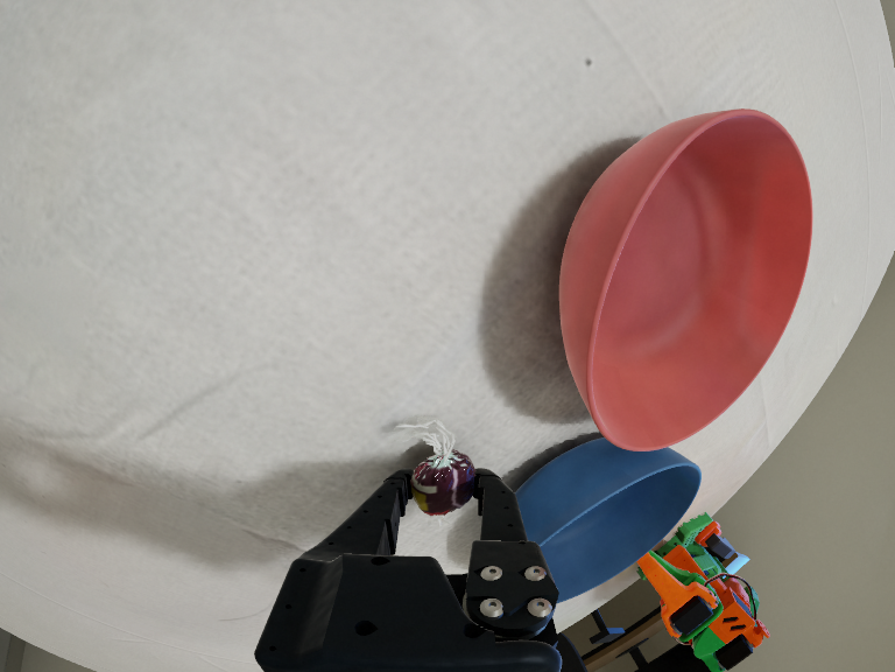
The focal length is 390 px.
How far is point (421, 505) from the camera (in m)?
0.142
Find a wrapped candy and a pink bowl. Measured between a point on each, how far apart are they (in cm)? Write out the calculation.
Wrapped candy: at (453, 474), depth ≈ 14.0 cm
Pink bowl: at (713, 285), depth ≈ 15.5 cm
Difference across the image ≈ 14.5 cm
Depth difference = 15.5 - 14.0 = 1.5 cm
Distance = √(difference across the image² + depth difference²) = √(14.5² + 1.5²) = 14.6 cm
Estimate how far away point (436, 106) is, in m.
0.097
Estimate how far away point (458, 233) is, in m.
0.118
